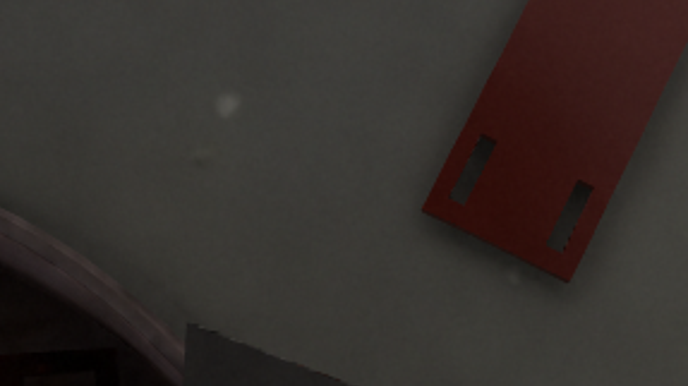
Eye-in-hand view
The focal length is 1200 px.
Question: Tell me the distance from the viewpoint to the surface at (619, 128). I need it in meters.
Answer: 0.210 meters

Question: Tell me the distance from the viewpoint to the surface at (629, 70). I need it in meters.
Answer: 0.213 meters

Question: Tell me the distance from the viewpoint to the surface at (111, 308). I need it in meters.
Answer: 0.171 meters

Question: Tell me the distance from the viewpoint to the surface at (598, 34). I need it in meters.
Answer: 0.215 meters

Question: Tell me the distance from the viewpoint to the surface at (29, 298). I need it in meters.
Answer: 0.201 meters

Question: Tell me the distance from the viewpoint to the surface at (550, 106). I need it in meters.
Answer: 0.212 meters

